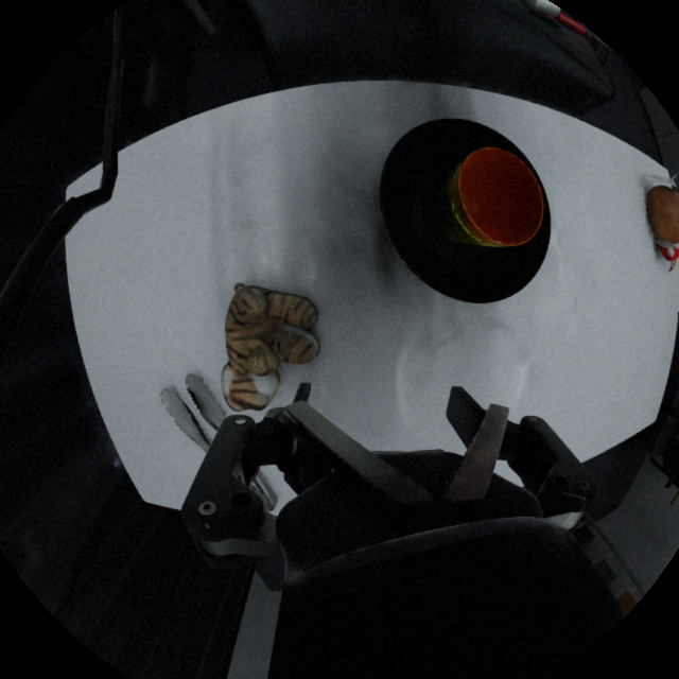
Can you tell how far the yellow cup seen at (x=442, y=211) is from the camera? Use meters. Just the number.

0.199

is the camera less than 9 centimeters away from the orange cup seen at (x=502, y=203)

no

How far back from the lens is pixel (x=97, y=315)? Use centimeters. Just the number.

29.3

